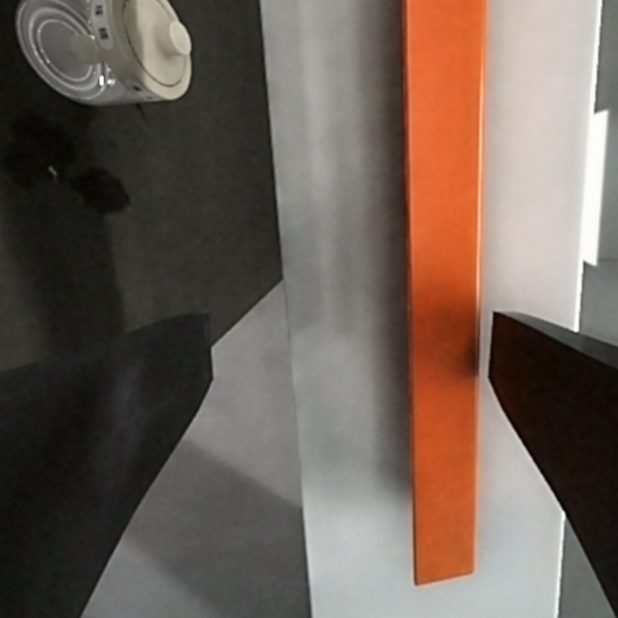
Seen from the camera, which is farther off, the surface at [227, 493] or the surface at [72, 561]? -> The surface at [227, 493].
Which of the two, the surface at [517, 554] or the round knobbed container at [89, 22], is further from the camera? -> The round knobbed container at [89, 22].
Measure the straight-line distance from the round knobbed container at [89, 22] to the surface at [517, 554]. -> Approximately 35.2 cm.
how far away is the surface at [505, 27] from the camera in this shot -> Approximately 7.3 cm.
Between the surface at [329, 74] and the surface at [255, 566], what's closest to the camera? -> The surface at [329, 74].
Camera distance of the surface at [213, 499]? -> Approximately 29.1 cm.
